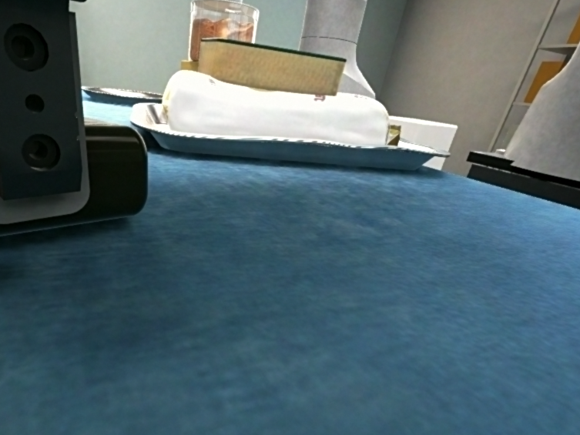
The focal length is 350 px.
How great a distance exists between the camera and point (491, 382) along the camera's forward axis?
2.91 inches

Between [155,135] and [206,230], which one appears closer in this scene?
[206,230]

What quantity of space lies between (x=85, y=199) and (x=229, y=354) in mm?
47

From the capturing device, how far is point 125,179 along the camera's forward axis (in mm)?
100

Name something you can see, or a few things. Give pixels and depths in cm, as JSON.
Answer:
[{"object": "silver metal tray", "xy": [248, 147], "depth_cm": 25.0}]

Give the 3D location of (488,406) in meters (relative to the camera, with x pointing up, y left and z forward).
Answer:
(-0.034, -0.034, 0.067)

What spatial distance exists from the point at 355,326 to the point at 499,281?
0.066m

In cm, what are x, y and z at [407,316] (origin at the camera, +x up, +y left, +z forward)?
(-2.5, -2.7, 9.2)

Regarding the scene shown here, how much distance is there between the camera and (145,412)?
46 mm

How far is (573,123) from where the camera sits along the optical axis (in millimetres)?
397

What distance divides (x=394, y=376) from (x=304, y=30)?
795 mm

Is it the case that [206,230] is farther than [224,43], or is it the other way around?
[224,43]

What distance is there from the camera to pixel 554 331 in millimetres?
100

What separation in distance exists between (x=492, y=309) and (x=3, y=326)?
117 mm

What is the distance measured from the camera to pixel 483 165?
455 millimetres

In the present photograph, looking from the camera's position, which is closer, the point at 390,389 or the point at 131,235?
the point at 390,389

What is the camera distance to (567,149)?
15.56 inches

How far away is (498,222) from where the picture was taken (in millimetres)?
201
